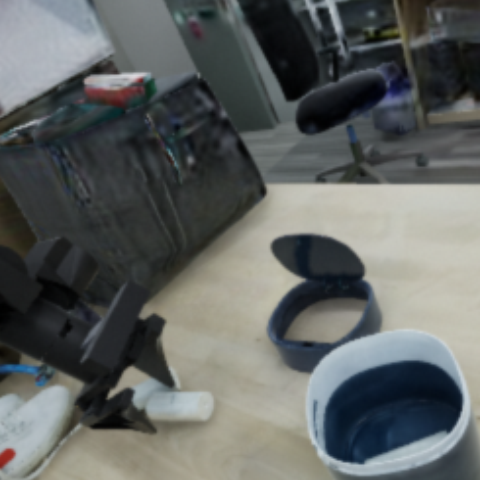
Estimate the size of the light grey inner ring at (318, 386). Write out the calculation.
Actual span ~ 13.5 cm
Edge pixels: (307, 422), (465, 383)
Apparent span = sqrt((465 - 307)**2 + (422 - 383)**2) = 163 px
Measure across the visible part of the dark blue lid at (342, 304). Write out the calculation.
Actual span ~ 13.6 cm
Edge pixels: (278, 302), (379, 306)
Apparent span = sqrt((379 - 278)**2 + (306 - 302)**2) = 101 px
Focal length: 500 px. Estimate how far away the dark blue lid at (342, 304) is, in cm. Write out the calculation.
Distance = focal length * actual span / apparent span = 500 * 13.6 / 101 = 67.3 cm
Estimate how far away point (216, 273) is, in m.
0.876
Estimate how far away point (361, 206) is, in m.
0.879
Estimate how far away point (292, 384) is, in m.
0.602
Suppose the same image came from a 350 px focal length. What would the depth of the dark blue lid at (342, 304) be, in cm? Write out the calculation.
Distance = focal length * actual span / apparent span = 350 * 13.6 / 101 = 47.1 cm
